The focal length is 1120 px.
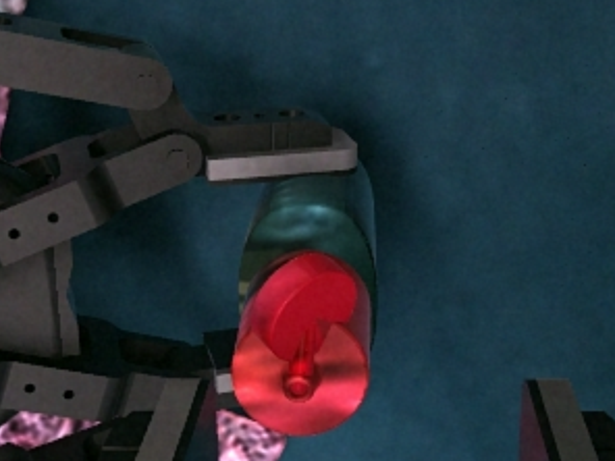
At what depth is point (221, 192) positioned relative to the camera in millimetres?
330

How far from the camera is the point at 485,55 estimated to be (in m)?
0.312

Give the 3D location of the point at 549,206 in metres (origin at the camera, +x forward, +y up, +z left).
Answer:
(0.327, 0.007, -0.071)

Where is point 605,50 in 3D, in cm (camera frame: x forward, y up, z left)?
(30.9, 5.0, -8.4)

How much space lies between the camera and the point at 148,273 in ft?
1.119

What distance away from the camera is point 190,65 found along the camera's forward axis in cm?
31.7

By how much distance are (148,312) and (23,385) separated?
0.083 metres

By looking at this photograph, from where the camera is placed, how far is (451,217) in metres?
0.330

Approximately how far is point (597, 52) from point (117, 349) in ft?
0.504

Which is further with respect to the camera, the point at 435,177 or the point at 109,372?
the point at 435,177

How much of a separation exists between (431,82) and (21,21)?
116 mm

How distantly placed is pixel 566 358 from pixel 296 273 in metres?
0.159

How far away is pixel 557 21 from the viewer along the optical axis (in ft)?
1.007

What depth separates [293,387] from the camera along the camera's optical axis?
22.2cm

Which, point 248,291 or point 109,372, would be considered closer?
point 248,291

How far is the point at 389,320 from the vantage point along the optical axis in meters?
0.343

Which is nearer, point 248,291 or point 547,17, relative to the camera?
point 248,291

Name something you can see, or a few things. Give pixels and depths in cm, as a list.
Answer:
- dark ink bottle (273,227): 25.4 cm
